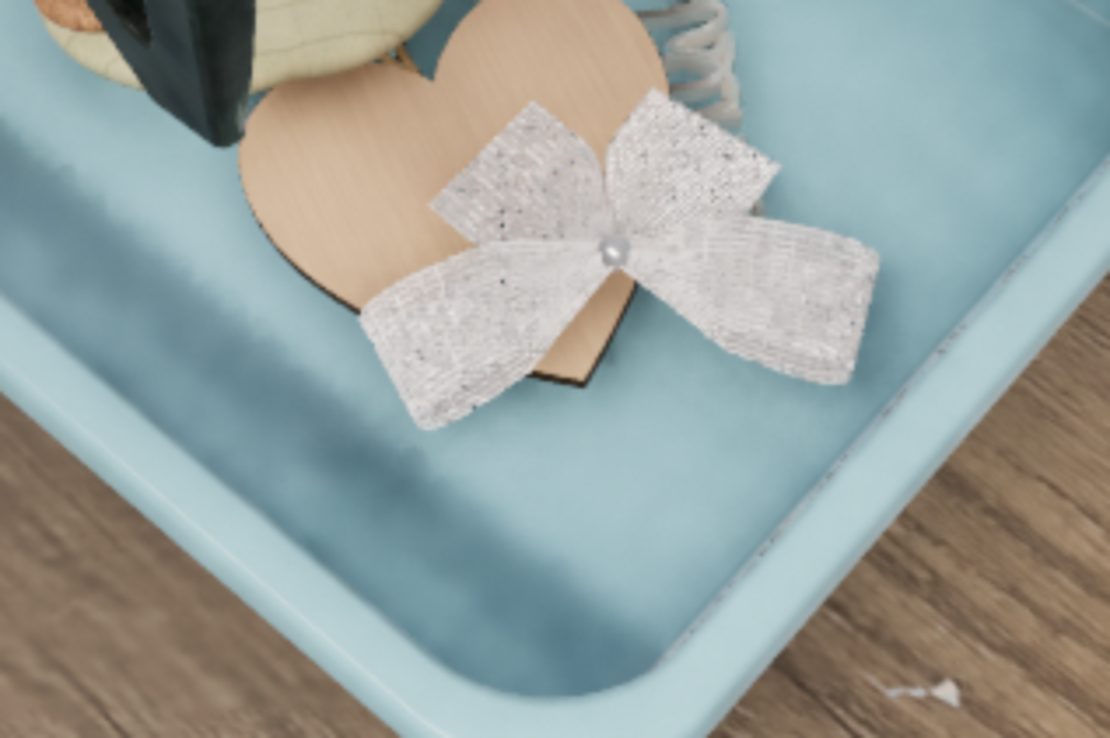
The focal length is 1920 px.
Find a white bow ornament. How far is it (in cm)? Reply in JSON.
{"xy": [789, 306], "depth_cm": 30.1}
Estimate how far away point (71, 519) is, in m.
0.309
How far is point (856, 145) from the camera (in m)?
0.340
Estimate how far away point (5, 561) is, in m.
0.306
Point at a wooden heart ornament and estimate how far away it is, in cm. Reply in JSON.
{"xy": [337, 215], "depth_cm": 32.5}
